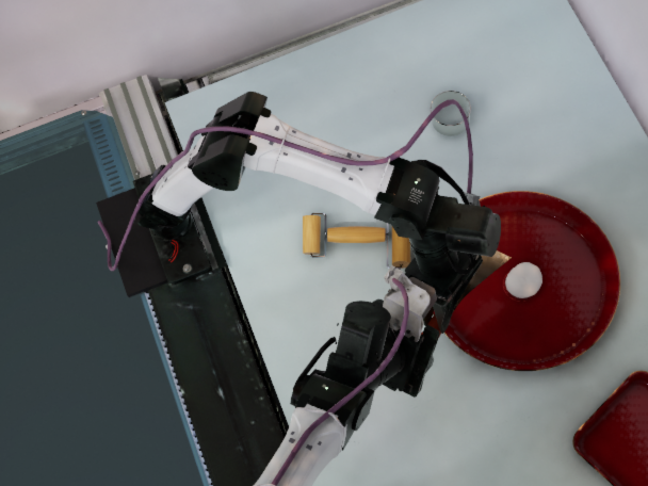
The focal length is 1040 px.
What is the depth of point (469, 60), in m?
1.807
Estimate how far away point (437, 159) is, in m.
1.734
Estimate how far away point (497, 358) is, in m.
1.591
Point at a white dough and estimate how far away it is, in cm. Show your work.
Location: (530, 276)
Edge pixels: (511, 294), (538, 267)
Size in pixels = sqrt((538 - 511)^2 + (294 - 267)^2) = 38 px
True size: about 6.0 cm
Distance from the camera = focal length * true size / size in pixels = 1040 * 6.0 / 38 = 164.2 cm
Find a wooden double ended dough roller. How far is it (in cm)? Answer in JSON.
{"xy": [362, 237], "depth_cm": 165.3}
